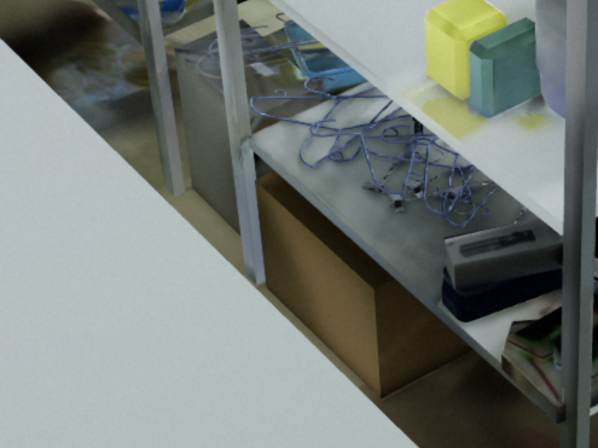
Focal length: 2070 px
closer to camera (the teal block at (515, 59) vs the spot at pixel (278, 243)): teal block at (515, 59)
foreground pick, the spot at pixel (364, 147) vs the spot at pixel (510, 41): spot at pixel (510, 41)
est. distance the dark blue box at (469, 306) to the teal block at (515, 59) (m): 0.56
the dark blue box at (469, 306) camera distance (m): 4.02
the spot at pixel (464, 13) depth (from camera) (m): 3.75
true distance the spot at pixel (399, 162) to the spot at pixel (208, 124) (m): 0.62
